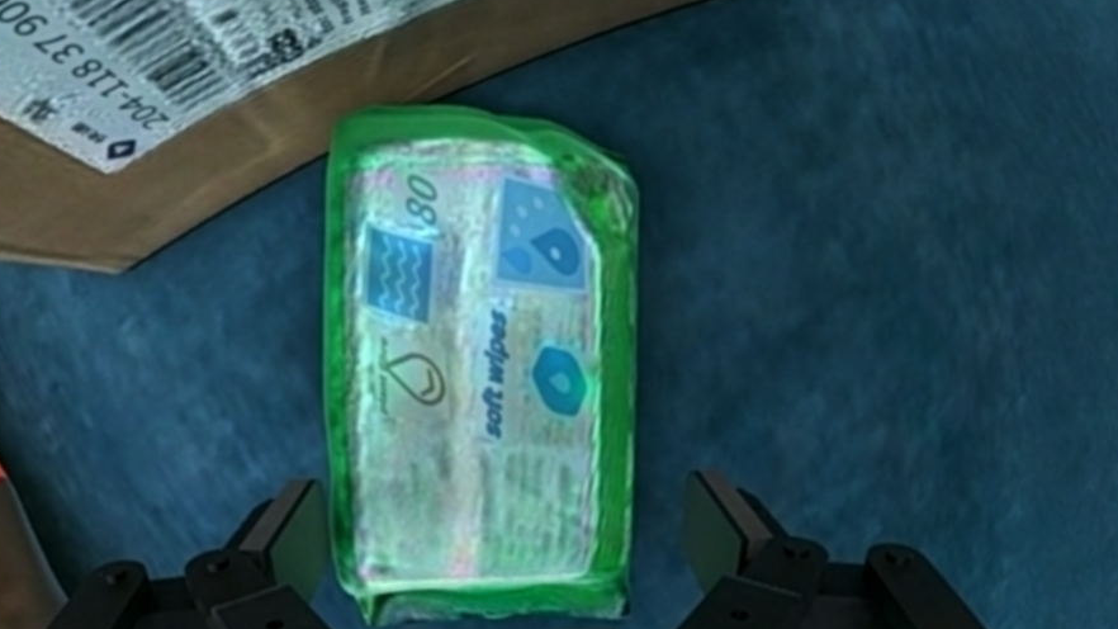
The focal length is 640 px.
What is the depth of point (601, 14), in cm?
15.7
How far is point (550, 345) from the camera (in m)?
0.14
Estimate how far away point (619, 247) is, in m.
0.15
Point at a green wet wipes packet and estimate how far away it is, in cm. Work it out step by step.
Location: (435, 232)
Edge pixels: (323, 364), (636, 369)
Span in the image = √((636 - 323)² + (369 - 364)²) = 313 px
Actual span ≈ 7.4 cm
Distance from the camera = focal length · actual span / span in the image = 640 · 7.4 / 313 = 15.1 cm
